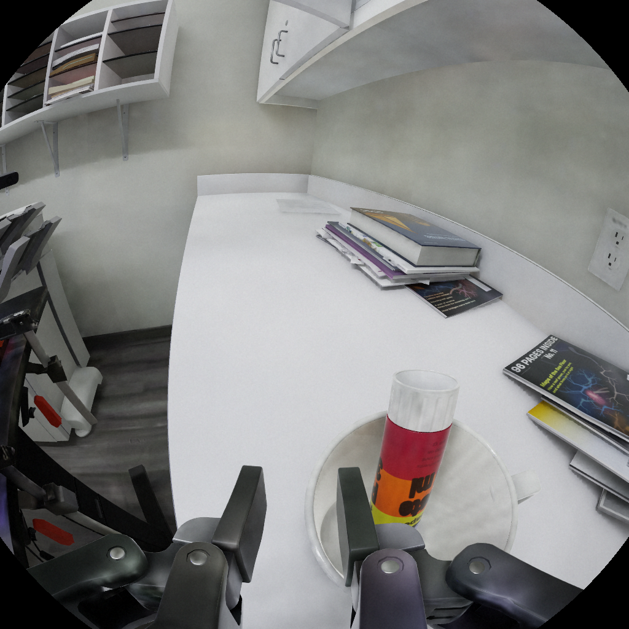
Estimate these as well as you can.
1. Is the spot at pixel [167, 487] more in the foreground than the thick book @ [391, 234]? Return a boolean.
false
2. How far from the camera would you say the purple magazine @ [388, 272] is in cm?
around 42.1 centimetres
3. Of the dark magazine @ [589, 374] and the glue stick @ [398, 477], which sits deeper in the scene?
the dark magazine
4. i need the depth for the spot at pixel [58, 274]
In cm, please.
around 84.6 centimetres
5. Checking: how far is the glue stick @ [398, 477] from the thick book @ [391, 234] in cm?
around 44.2 centimetres
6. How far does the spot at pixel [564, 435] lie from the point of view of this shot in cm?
around 16.2 centimetres
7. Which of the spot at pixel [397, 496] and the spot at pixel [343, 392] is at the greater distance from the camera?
the spot at pixel [343, 392]
